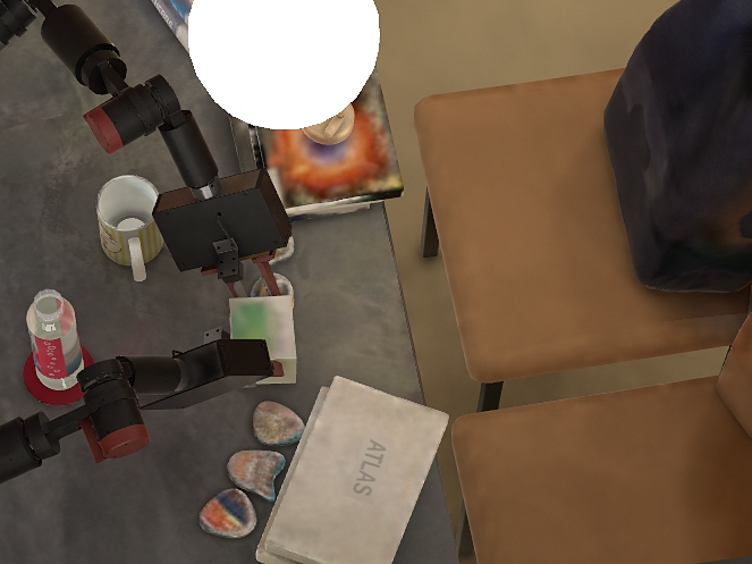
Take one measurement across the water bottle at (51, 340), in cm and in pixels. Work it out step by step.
True size ≈ 5.5 cm
Endpoints: (31, 344), (78, 335)
Size in pixels = √((78 − 31)² + (344 − 335)²) = 48 px
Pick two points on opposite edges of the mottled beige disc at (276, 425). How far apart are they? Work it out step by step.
True size ≈ 5.3 cm
Endpoints: (267, 444), (286, 407)
Size in pixels = √((286 − 267)² + (444 − 407)²) = 42 px
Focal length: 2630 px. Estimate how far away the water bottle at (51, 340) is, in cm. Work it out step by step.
Depth = focal length × true size / size in pixels = 2630 × 5.5 / 48 = 301.4 cm
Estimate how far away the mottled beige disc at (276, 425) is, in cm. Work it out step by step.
Depth = focal length × true size / size in pixels = 2630 × 5.3 / 42 = 331.9 cm
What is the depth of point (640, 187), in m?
3.537
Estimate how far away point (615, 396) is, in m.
3.534
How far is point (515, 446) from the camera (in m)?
3.495
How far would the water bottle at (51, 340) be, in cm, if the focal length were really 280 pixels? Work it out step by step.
Depth = focal length × true size / size in pixels = 280 × 5.5 / 48 = 32.1 cm
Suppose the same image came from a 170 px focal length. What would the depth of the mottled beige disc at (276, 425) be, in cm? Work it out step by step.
Depth = focal length × true size / size in pixels = 170 × 5.3 / 42 = 21.5 cm
